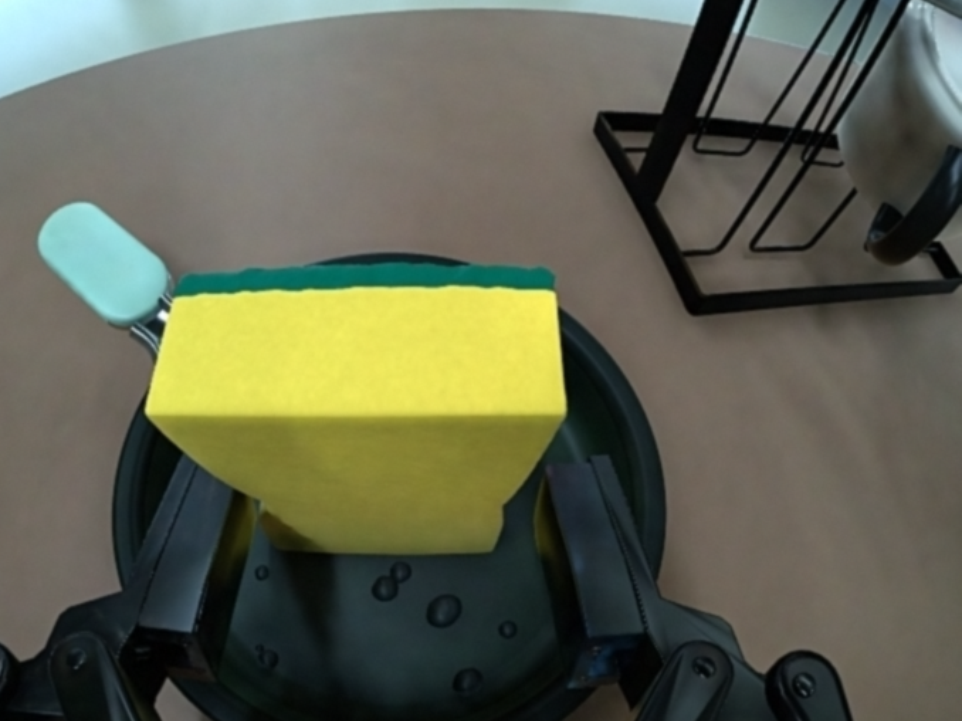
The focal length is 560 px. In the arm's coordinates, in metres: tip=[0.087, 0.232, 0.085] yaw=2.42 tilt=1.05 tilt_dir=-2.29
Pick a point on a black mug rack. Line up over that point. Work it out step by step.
Black mug rack: pixel (683, 115)
Spot straight below the gripper: (400, 507)
Offset right in the image ≈ 0.112 m
Offset up in the image ≈ 0.138 m
Image right, in the arm's axes = (cos(yaw), sin(yaw)) = (cos(2.42), sin(2.42)) = (-0.751, 0.661)
Image up, in the arm's axes = (-sin(yaw), cos(yaw)) = (-0.661, -0.751)
Move = offset right * image right + offset up * image up = 0.112 * (-0.751, 0.661) + 0.138 * (-0.661, -0.751) = (-0.175, -0.030) m
Goal = tip + move = (0.087, 0.232) + (-0.175, -0.030) = (-0.088, 0.202) m
Length of the move = sqrt((-0.175)^2 + (-0.030)^2) = 0.178 m
Lined up before moving (within 0.02 m)? 0.178 >= 0.02, so no
